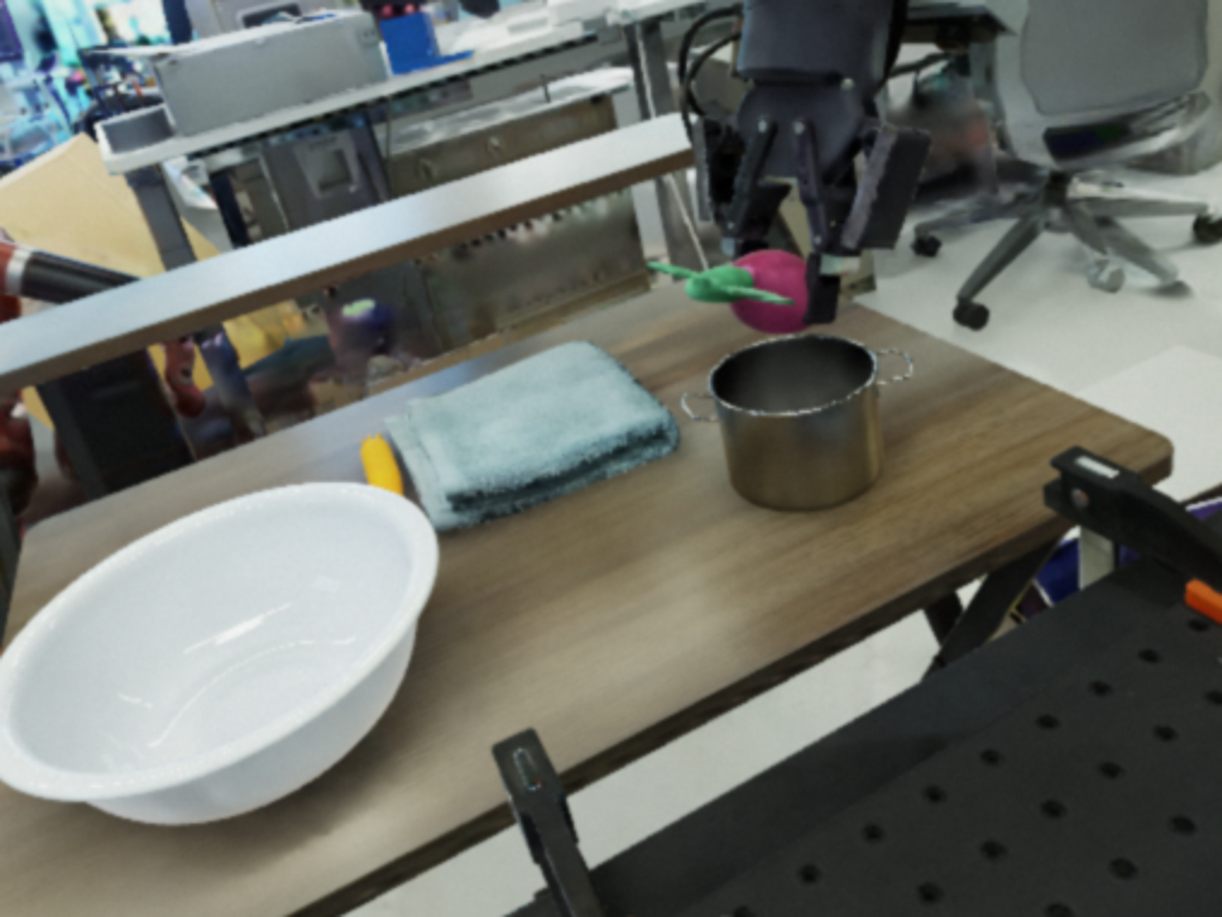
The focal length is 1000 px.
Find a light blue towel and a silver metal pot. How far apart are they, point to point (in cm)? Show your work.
Light blue towel: pixel (606, 411), depth: about 66.0 cm
Silver metal pot: pixel (824, 418), depth: about 52.8 cm
Offset across the image: about 11.4 cm
Depth offset = 66.0 - 52.8 = 13.2 cm
Straight-line distance = sqrt(offset across the image^2 + depth offset^2) = sqrt(11.4^2 + 13.2^2) = 17.4 cm
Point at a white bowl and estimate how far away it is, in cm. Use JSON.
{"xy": [164, 630], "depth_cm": 53.3}
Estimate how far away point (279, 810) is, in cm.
44.2
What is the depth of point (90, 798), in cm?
37.4
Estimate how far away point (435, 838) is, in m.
0.411
